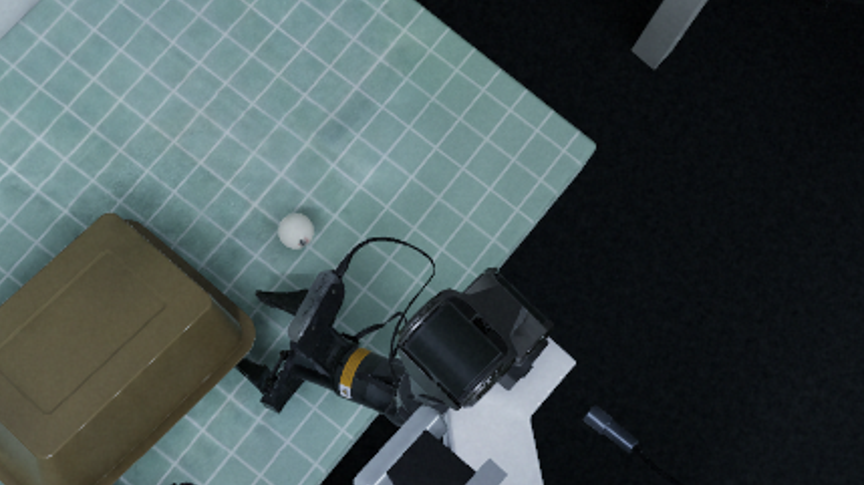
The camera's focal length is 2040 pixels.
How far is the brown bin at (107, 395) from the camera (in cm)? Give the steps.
Physical span: about 21.7 cm
Edges: (16, 291), (162, 436)
Span in pixels = sqrt((162 - 16)^2 + (436 - 291)^2) = 206 px
Distance = focal length * physical span / span in pixels = 2040 * 21.7 / 206 = 214.9 cm
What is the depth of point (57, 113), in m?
2.33
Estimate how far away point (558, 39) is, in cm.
326.6
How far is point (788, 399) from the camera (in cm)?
310.3
